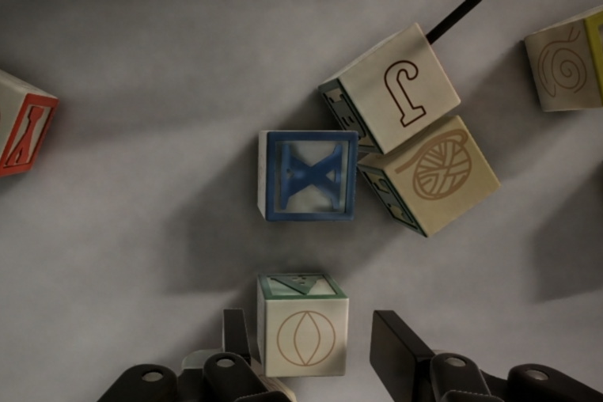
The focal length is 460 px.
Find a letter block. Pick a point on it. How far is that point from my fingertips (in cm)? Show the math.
Where the fingertips would meet: pixel (305, 334), depth ≈ 17.0 cm
Letter block: pixel (328, 162), depth ≈ 15.1 cm
Forward = object depth - fingertip depth = 15.1 - 17.0 = -1.9 cm
Right of the fingertips ≈ 0.5 cm
Down from the fingertips ≈ -6.1 cm
Straight-line distance = sqrt(forward^2 + right^2 + down^2) = sqrt((-1.9)^2 + 0.5^2 + (-6.1)^2) = 6.4 cm
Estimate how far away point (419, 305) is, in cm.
19.6
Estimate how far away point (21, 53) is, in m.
0.169
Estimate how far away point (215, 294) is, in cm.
19.1
